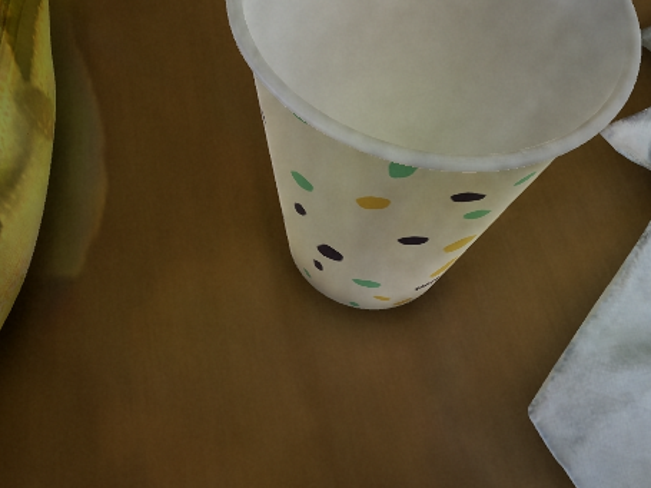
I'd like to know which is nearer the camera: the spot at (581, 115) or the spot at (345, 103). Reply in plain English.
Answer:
Going with the spot at (581, 115).
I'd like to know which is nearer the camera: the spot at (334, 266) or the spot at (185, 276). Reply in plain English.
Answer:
Going with the spot at (334, 266).
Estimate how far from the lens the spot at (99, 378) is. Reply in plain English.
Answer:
Its depth is about 20.6 centimetres.
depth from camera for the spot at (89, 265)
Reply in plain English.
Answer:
Close to 22.4 centimetres.
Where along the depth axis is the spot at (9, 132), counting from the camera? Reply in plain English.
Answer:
About 21.4 centimetres.
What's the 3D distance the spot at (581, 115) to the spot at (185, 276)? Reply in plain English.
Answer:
About 14.0 centimetres.
